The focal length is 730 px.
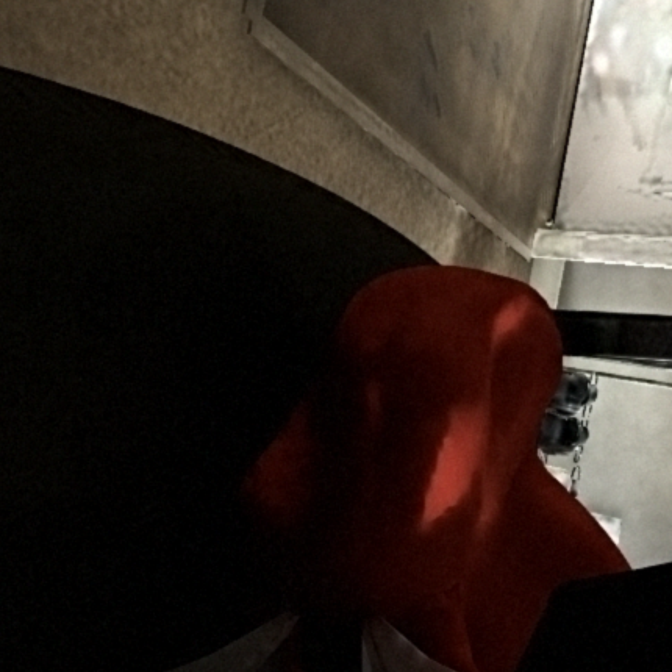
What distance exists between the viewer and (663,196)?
1.827 m

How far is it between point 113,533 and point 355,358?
0.176ft

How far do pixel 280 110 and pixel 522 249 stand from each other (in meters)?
1.045

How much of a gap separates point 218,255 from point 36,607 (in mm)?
73

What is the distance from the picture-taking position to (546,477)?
0.138 meters

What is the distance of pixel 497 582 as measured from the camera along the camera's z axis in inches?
4.81

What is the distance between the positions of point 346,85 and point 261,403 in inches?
37.62

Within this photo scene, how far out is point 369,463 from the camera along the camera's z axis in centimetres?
11.0

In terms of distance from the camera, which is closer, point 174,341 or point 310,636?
point 310,636

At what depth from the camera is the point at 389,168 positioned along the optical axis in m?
1.188

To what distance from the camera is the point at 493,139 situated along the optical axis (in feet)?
5.115

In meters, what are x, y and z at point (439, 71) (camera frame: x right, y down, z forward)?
(0.183, -0.459, 1.298)

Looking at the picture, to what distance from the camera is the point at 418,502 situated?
0.355 ft

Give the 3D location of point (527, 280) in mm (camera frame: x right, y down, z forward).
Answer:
(505, -142, 1908)

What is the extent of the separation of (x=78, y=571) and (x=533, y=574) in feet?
0.257

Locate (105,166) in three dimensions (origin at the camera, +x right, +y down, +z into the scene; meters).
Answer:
(-0.039, -0.028, 0.126)

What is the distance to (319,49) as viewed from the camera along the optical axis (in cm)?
98.1

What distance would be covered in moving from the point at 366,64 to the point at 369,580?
3.506 feet

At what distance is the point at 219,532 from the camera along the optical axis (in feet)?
0.499
